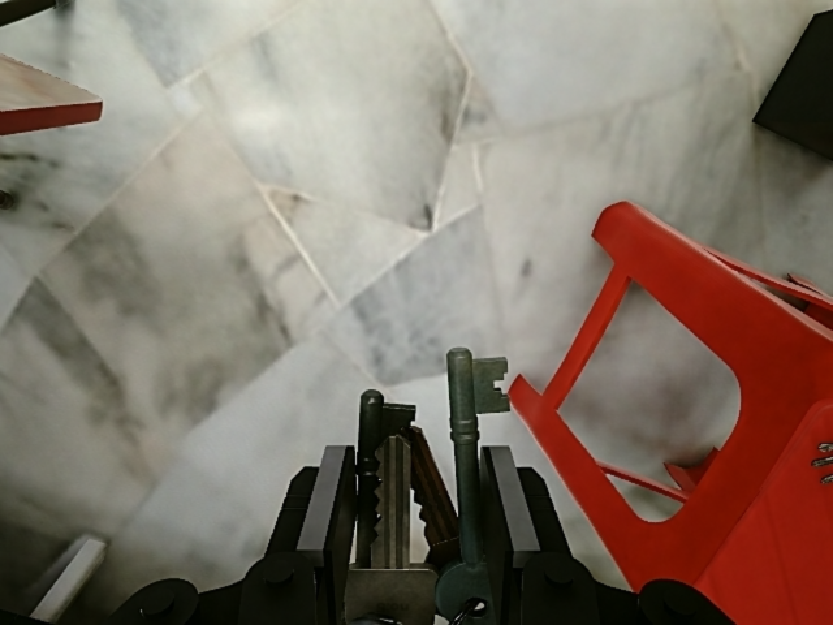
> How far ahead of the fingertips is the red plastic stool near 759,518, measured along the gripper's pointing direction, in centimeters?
About 22.8 cm.
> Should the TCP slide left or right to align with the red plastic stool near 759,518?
Right, I think.
